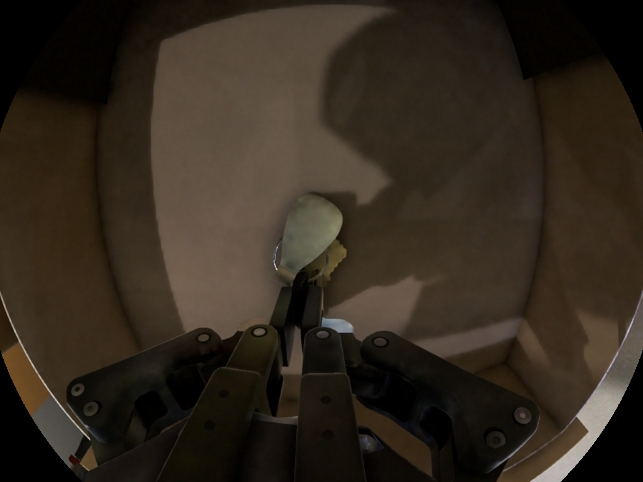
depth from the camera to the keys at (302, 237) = 0.108 metres
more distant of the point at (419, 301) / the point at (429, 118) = the point at (419, 301)
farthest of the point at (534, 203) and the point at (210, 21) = the point at (534, 203)
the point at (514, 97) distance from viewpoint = 0.095 metres
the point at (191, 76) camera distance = 0.095 metres
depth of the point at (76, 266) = 0.089 metres
